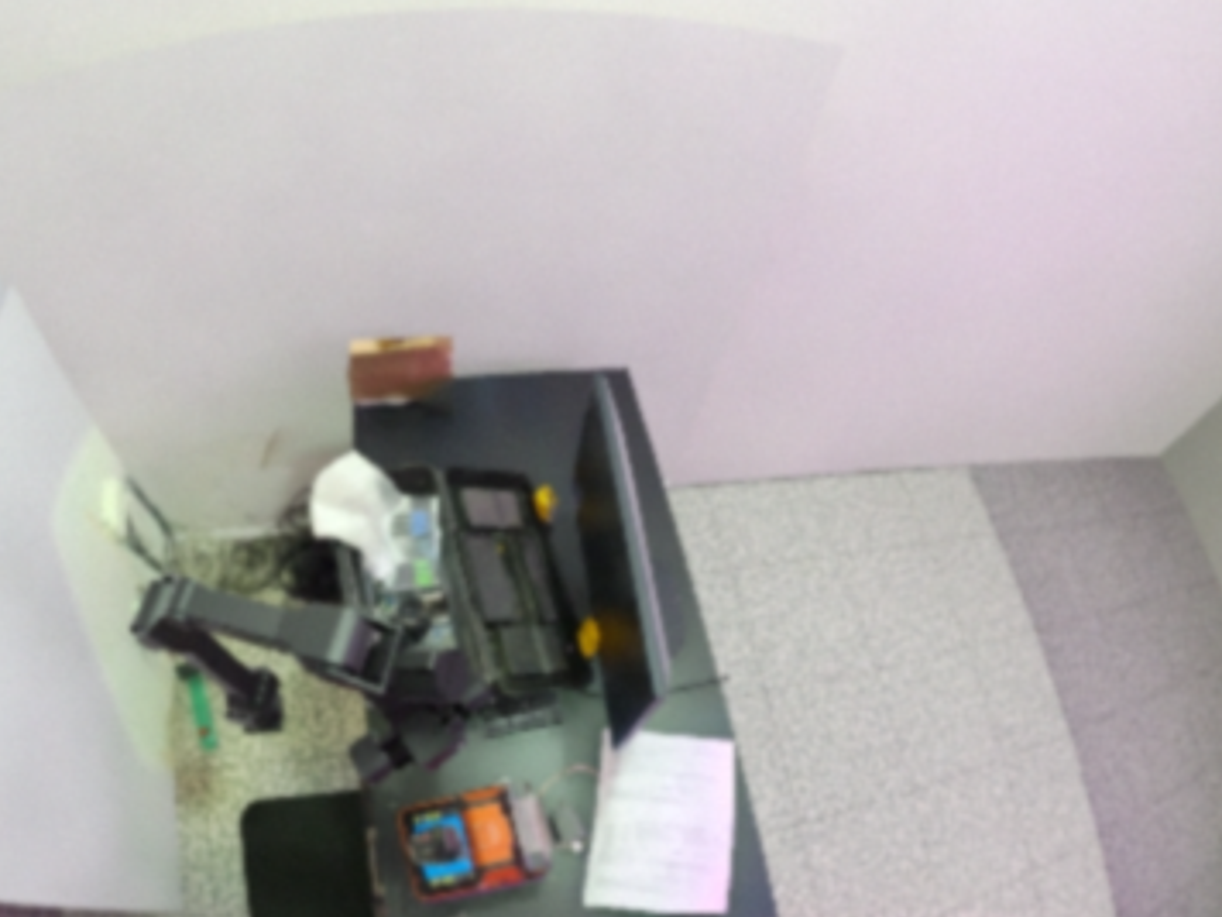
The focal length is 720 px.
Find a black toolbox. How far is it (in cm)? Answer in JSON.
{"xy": [499, 626], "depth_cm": 110.4}
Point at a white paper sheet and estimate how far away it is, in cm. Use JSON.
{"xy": [688, 870], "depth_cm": 100.4}
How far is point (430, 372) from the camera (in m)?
1.293
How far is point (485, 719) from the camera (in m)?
1.103
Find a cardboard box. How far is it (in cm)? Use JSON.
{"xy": [413, 362], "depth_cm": 130.1}
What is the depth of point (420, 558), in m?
1.136
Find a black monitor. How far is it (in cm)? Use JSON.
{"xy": [650, 613], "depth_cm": 84.9}
